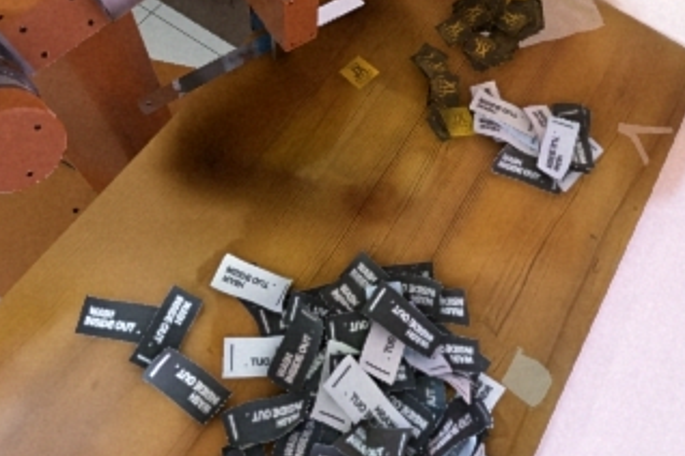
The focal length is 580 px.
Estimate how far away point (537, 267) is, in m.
0.681
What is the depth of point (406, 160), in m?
0.727
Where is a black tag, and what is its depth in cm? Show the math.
Location: (173, 371)
Opposite edges: (154, 359), (217, 408)
Apparent span = sqrt((217 - 154)**2 + (408 - 359)**2) = 80 px
Physical span ~ 8.0 cm
Distance = focal length * physical span / apparent span = 580 * 8.0 / 80 = 58.0 cm
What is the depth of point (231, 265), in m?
0.649
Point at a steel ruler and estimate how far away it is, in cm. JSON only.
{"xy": [240, 59], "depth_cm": 76.8}
